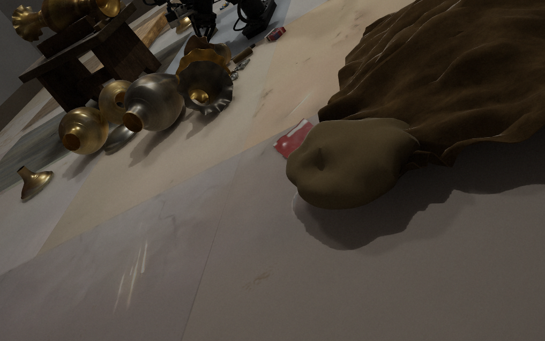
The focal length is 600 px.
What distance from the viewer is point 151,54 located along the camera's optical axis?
2160 mm

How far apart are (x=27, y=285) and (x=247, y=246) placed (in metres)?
0.651

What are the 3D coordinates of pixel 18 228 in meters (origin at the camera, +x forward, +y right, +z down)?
(1.665, -0.699, 0.159)

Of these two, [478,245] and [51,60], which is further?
[51,60]

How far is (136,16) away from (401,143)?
127.77 inches

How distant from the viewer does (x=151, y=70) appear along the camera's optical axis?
214.4 cm

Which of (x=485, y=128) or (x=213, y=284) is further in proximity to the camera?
(x=213, y=284)

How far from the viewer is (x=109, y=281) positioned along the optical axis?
3.446ft

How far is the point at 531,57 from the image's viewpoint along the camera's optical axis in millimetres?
660

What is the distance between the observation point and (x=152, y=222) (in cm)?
113.4

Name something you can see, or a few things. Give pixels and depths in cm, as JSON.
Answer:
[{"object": "brown wooden bench", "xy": [65, 84], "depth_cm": 223.4}]

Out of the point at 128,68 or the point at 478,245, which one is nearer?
the point at 478,245

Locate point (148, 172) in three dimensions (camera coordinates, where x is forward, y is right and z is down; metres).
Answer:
(1.367, -0.280, 0.005)

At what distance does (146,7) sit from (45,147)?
5.191 feet

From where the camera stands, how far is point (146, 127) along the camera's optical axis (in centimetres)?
150.6

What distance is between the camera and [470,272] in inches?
22.88

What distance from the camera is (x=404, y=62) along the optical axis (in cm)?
78.7

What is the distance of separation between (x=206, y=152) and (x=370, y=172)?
1.968 feet
